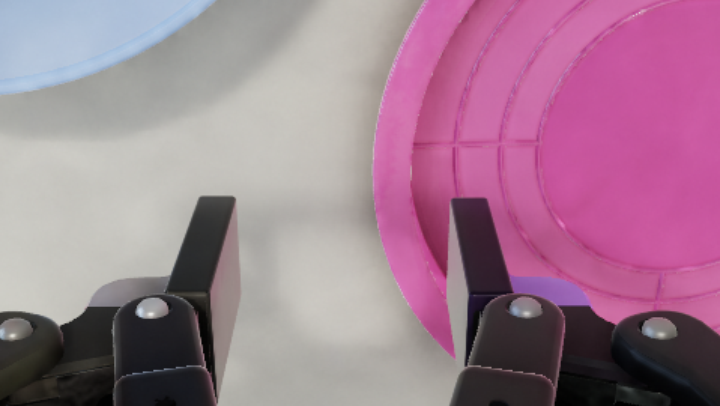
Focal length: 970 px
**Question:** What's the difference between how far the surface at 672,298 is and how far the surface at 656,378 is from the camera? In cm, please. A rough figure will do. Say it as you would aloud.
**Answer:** Sixteen centimetres.

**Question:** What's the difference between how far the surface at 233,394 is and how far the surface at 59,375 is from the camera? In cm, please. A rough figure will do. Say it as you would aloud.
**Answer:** Seventeen centimetres.

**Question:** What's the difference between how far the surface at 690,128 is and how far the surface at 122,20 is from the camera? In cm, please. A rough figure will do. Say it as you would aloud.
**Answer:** Eight centimetres.

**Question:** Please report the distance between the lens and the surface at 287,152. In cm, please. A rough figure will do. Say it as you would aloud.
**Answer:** Twenty-seven centimetres.

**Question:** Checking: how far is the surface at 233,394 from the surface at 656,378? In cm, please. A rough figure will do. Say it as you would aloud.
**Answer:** Twenty centimetres.

